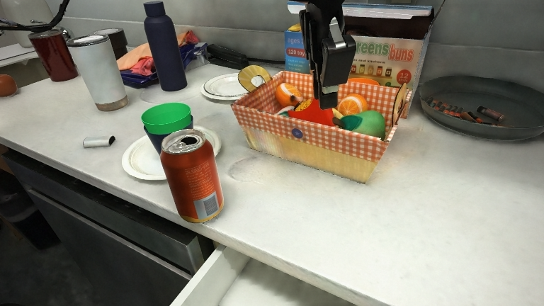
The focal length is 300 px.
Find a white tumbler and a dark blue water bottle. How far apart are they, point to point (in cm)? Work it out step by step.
White tumbler: pixel (110, 88), depth ≈ 70.5 cm
Dark blue water bottle: pixel (166, 39), depth ≈ 74.2 cm
Gap in the image plane ≈ 17.8 cm
Depth gap = 74.2 - 70.5 = 3.7 cm
Distance = sqrt(gap in the image plane^2 + depth gap^2) = sqrt(17.8^2 + 3.7^2) = 18.2 cm
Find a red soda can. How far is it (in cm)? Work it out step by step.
Position in the image: (200, 200)
Opposite edges: (178, 130), (208, 220)
Span in pixels = sqrt((208 - 178)^2 + (220 - 130)^2) = 95 px
Real span ≈ 12.9 cm
Depth = focal length * real span / span in pixels = 300 * 12.9 / 95 = 40.7 cm
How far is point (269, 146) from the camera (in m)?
0.53
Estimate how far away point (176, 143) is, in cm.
37.4
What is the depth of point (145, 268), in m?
0.63
